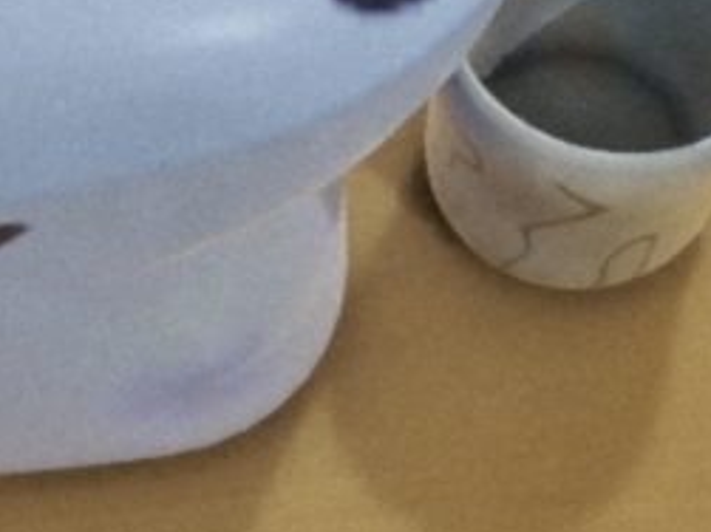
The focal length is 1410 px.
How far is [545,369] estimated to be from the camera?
43.3 cm

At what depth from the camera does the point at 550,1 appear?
1.431 ft

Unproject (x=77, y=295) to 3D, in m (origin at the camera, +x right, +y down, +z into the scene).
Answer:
(-0.055, 0.006, 0.275)

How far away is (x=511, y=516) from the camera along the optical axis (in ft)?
1.374

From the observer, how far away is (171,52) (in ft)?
0.685

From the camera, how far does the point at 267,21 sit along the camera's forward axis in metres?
0.212

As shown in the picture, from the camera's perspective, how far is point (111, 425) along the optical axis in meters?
0.370

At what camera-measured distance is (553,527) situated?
0.418 meters

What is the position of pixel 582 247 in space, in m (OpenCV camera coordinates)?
(0.061, -0.005, 0.398)

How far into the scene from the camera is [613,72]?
0.462m

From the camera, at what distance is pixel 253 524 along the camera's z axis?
41.8 centimetres
